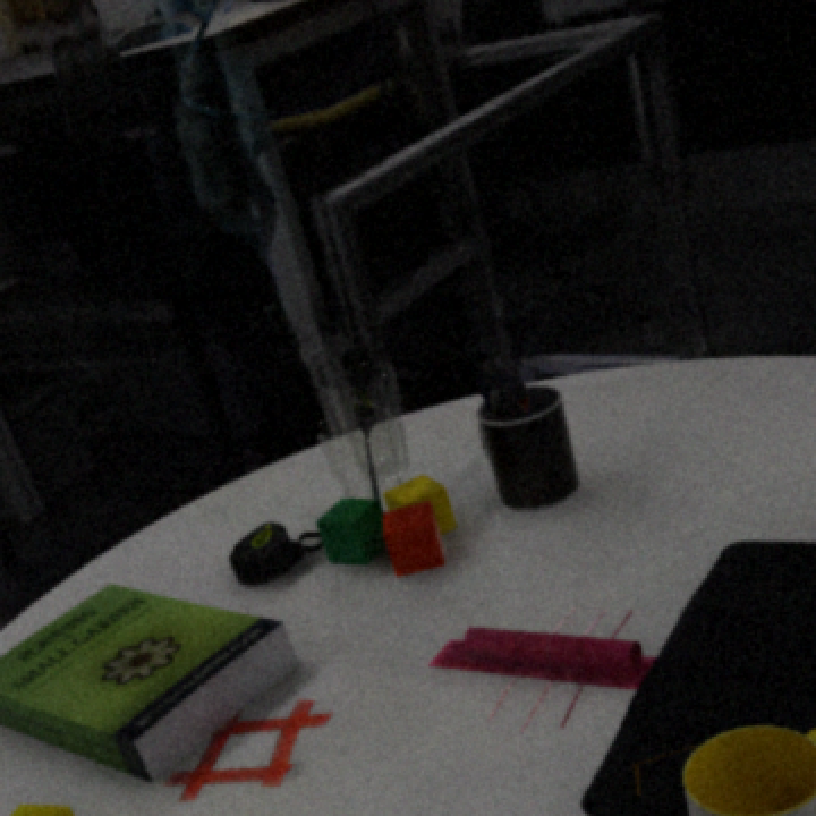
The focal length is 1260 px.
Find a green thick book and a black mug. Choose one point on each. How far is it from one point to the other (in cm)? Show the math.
Green thick book: pixel (125, 692), depth ~ 107.7 cm
Black mug: pixel (533, 449), depth ~ 124.2 cm
Difference across the image ~ 42.5 cm
Depth difference = 124.2 - 107.7 = 16.5 cm
Total distance = sqrt(difference across the image**2 + depth difference**2) = sqrt(42.5**2 + 16.5**2) = 45.6 cm
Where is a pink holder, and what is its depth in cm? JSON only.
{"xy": [504, 647], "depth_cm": 103.1}
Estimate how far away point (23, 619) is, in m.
1.361
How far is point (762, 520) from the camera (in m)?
1.151
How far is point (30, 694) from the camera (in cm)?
111.8
